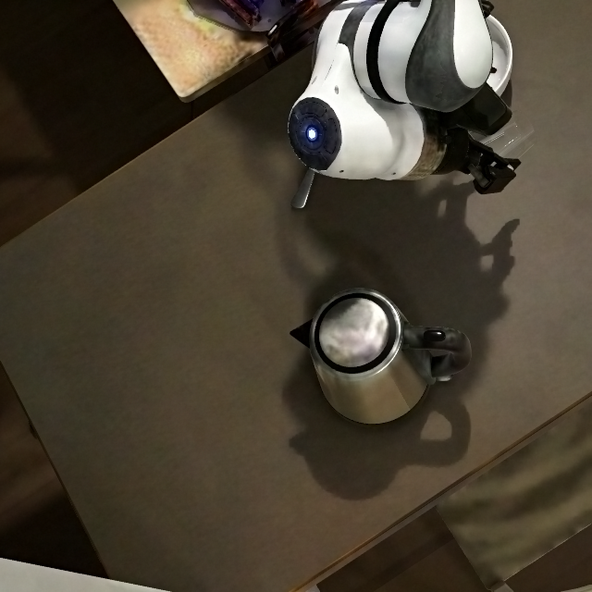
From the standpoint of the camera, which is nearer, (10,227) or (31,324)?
(31,324)

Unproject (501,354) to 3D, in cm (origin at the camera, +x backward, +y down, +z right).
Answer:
(-125.7, 7.3, 25.5)

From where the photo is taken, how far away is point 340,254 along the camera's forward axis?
1348mm

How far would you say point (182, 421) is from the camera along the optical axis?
1.32 m

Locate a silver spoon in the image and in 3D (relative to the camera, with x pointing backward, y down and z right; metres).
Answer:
(304, 190), at (-1.388, -0.145, 0.012)

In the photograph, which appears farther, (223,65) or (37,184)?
(37,184)

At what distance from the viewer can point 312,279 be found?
134.5 cm

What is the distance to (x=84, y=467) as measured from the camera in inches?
52.13

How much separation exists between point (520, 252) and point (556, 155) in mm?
143

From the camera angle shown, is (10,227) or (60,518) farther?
(10,227)

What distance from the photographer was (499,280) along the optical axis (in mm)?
1289

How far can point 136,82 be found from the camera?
8.628 feet

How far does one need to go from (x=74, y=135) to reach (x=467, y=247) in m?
1.56

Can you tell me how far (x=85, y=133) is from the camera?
8.566ft

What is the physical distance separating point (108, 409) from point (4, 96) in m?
1.61

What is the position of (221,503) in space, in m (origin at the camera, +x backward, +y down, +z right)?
(-1.269, 0.260, -0.093)

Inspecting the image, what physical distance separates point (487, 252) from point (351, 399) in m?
0.29

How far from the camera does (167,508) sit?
1.28 m
